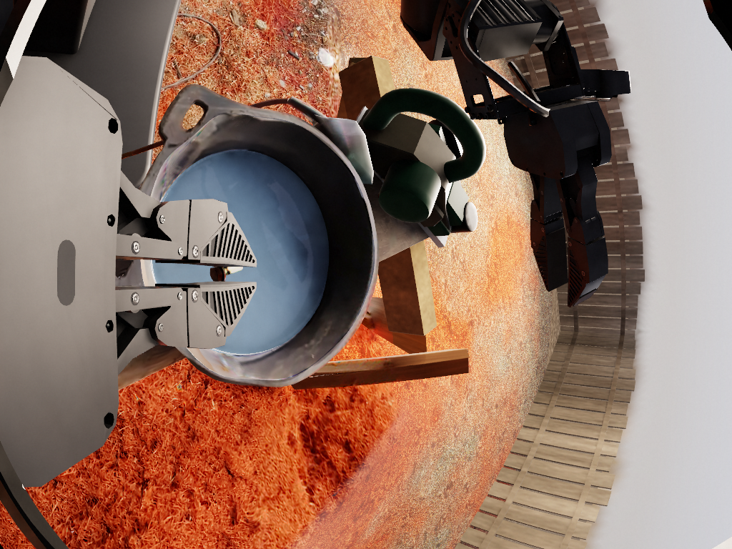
Q1. Distance from the planer at (402, 147) to point (359, 298)? Round it.
A1. 22 centimeters

Q2. When you look at this picture and think about how far things are from the camera, which would you say is nearer, point (359, 298) or the planer at (402, 147)?
A2. point (359, 298)

Q3. Please compute the straight-line distance between point (179, 10) and point (380, 230). Round it.
A3. 110 centimeters

